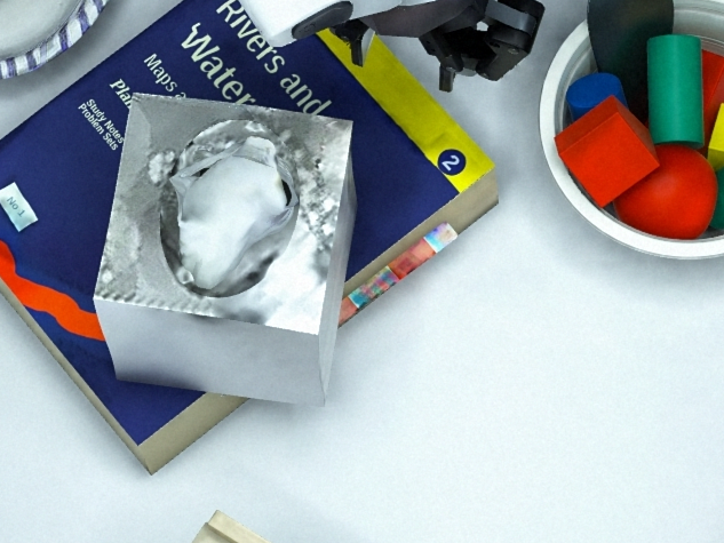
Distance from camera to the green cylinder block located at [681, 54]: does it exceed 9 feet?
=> No.
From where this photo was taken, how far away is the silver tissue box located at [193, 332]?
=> Around 5.9 feet.
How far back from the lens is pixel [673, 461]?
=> Around 6.3 feet.
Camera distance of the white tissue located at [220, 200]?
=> Around 5.8 feet.
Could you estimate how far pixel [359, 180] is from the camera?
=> Around 6.4 feet.
